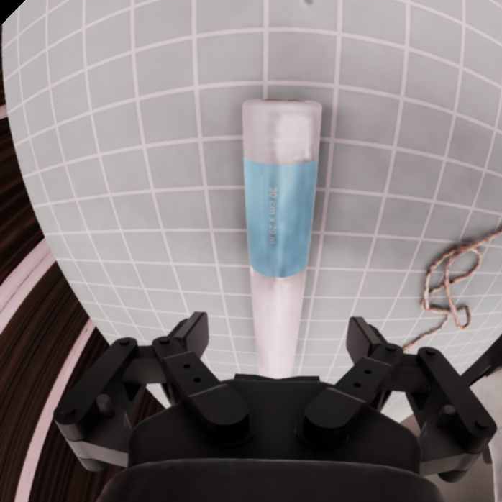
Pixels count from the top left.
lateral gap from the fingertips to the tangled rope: Right 17.2 cm.
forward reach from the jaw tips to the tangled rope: 5.9 cm.
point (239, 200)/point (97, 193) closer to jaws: Point (239, 200).
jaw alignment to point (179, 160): Left 7.5 cm, then up 11.1 cm.
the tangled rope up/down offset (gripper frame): Up 3.9 cm.
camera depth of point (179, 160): 16.9 cm.
